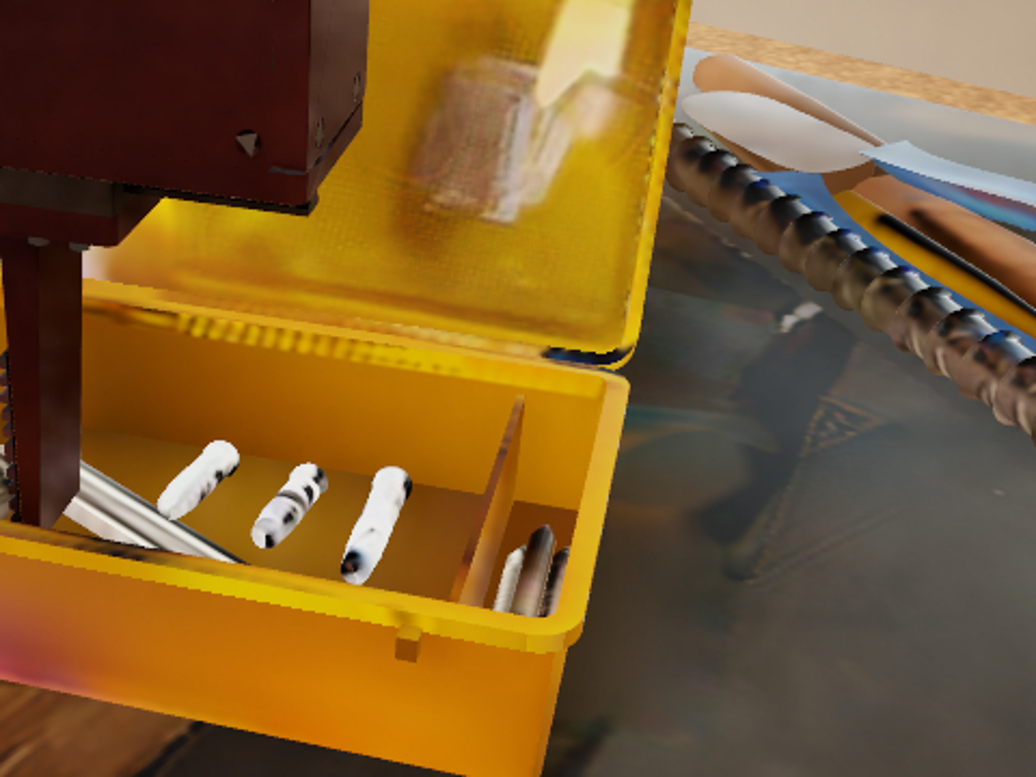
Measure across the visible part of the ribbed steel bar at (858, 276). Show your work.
True size ~ 2.2 cm
Endpoints: (838, 306), (878, 248)
Apparent size = sqrt((878 - 838)**2 + (306 - 248)**2) = 70 px
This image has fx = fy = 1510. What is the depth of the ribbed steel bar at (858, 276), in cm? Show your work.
Depth = focal length * true size / apparent size = 1510 * 2.2 / 70 = 47.5 cm
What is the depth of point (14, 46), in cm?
25.3
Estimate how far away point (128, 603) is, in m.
0.293
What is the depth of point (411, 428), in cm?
37.3
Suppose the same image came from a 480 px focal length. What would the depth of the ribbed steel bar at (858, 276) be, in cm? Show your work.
Depth = focal length * true size / apparent size = 480 * 2.2 / 70 = 15.1 cm
